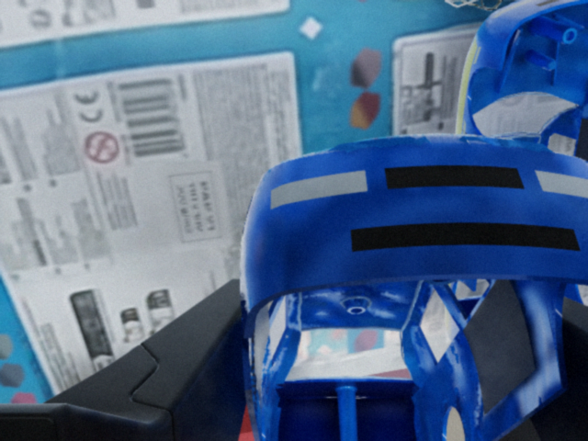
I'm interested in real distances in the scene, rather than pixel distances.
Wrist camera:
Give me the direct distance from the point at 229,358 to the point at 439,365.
0.077m
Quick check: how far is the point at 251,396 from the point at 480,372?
0.056m
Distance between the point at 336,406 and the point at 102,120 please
0.115m
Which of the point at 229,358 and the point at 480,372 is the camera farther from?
the point at 480,372
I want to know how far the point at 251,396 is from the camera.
0.084m
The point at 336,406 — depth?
0.170m
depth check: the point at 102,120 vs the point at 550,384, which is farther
the point at 102,120
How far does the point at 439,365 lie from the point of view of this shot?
0.144m
